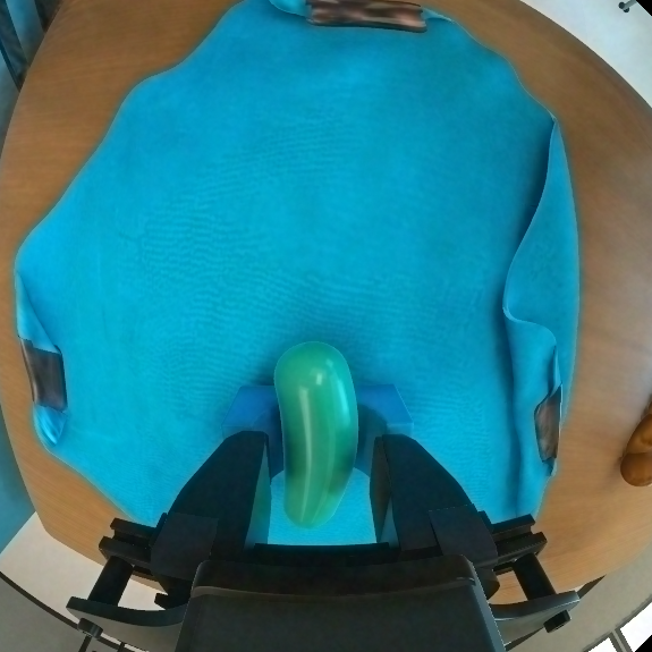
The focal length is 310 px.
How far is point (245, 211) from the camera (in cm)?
10.0
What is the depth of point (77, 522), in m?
0.156
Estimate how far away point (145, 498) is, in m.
0.137
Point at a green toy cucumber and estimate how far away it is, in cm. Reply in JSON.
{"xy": [324, 397], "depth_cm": 8.1}
